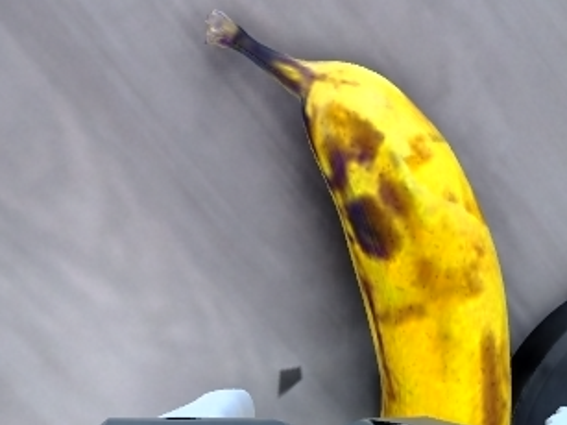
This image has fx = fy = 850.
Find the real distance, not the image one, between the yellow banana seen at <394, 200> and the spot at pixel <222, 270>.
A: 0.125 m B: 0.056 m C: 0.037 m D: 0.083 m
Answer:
B
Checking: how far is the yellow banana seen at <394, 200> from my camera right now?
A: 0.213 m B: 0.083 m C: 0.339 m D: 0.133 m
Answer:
A
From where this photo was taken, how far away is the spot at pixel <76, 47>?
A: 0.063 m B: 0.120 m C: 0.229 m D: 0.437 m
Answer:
C
